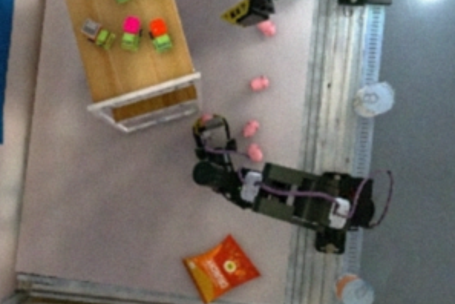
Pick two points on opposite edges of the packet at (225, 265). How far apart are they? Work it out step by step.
Actual span ≈ 15.3 cm
Opposite edges: (193, 282), (246, 255)
Span in the image = √((246 - 193)² + (282 - 255)²) = 59 px
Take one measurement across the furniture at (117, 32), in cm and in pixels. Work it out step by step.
Actual span ≈ 19.6 cm
Opposite edges: (77, 44), (178, 15)
Span in the image = √((178 - 77)² + (44 - 15)²) = 105 px
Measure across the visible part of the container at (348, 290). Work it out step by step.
Actual span ≈ 7.0 cm
Opposite edges: (343, 303), (364, 281)
Span in the image = √((364 - 343)² + (303 - 281)²) = 30 px
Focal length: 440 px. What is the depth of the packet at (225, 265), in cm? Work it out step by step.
Depth = focal length · actual span / span in the image = 440 · 15.3 / 59 = 114.1 cm
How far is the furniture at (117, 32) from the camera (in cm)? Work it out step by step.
Depth = focal length · actual span / span in the image = 440 · 19.6 / 105 = 82.1 cm
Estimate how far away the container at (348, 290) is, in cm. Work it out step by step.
Depth = focal length · actual span / span in the image = 440 · 7.0 / 30 = 102.7 cm
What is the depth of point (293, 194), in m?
0.73
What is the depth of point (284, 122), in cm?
111.7
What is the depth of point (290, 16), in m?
1.12
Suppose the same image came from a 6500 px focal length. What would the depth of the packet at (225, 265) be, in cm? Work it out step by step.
Depth = focal length · actual span / span in the image = 6500 · 15.3 / 59 = 1685.6 cm
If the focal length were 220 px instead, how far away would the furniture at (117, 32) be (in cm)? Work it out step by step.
Depth = focal length · actual span / span in the image = 220 · 19.6 / 105 = 41.1 cm
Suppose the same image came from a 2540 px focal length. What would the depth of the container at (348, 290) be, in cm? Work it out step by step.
Depth = focal length · actual span / span in the image = 2540 · 7.0 / 30 = 592.7 cm
